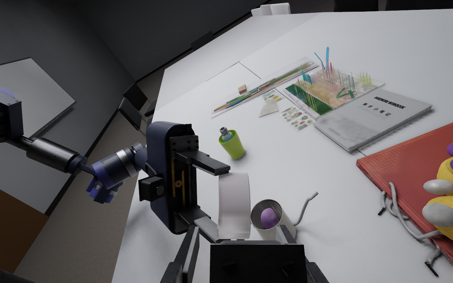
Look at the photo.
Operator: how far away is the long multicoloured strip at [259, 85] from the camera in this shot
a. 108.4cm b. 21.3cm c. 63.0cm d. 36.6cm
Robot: a. 108.4cm
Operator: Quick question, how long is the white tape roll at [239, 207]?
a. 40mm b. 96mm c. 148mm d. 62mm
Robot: d. 62mm
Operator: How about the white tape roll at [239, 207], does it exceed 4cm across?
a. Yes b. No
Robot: b. No
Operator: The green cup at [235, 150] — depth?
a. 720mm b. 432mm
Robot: a. 720mm
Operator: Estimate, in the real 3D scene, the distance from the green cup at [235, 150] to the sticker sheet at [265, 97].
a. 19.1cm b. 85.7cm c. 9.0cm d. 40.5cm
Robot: d. 40.5cm
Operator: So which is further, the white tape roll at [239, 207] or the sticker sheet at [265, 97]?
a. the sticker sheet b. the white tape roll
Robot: a. the sticker sheet
